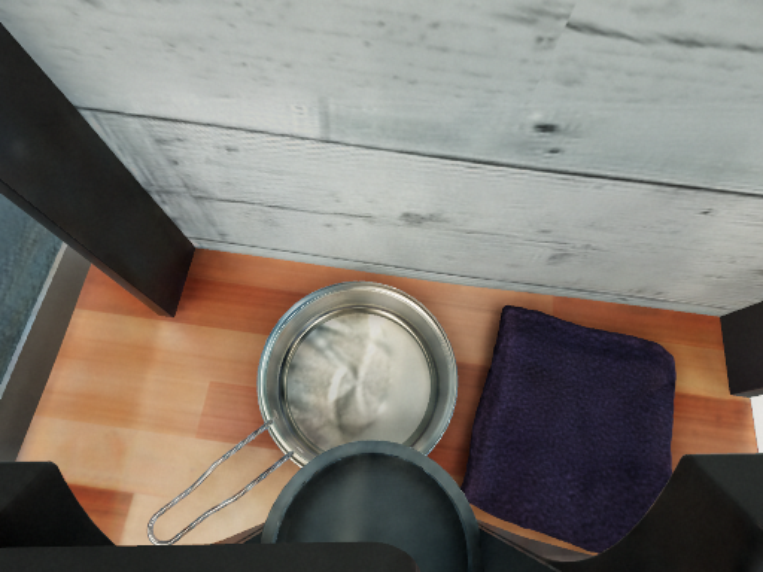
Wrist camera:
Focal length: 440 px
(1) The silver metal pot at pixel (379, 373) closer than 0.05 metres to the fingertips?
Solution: no
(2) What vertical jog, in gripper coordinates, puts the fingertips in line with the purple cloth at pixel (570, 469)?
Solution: 0.039 metres down
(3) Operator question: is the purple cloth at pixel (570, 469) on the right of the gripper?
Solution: yes
